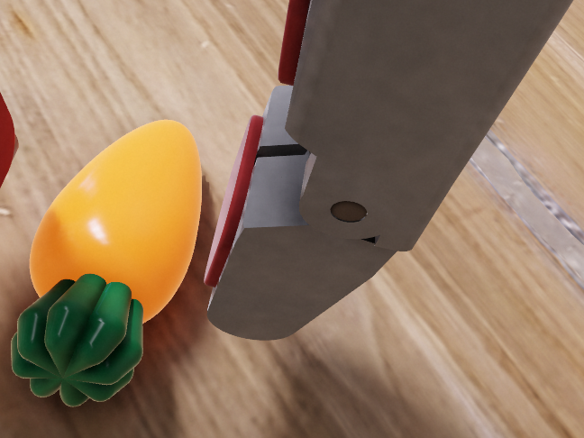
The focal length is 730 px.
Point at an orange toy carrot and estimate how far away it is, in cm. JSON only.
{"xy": [89, 270], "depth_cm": 16.5}
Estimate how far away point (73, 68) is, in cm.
24.9
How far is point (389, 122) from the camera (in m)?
0.100
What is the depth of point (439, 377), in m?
0.213
